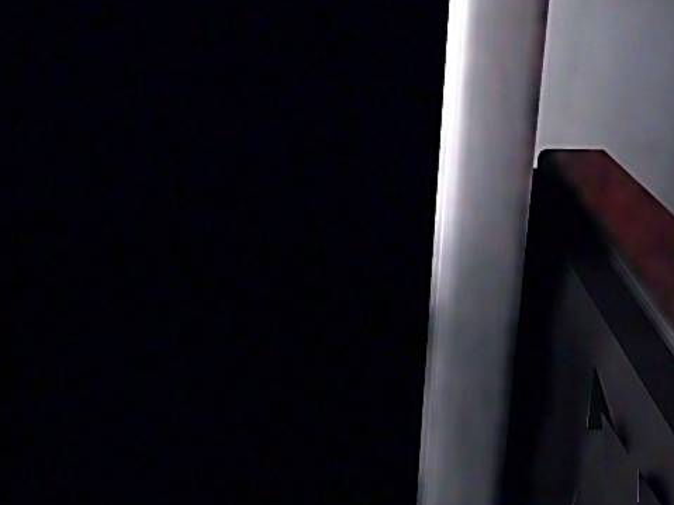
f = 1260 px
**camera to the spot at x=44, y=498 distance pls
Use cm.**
6.5 cm

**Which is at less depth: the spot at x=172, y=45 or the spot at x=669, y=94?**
the spot at x=172, y=45

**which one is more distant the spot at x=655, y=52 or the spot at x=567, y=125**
the spot at x=567, y=125

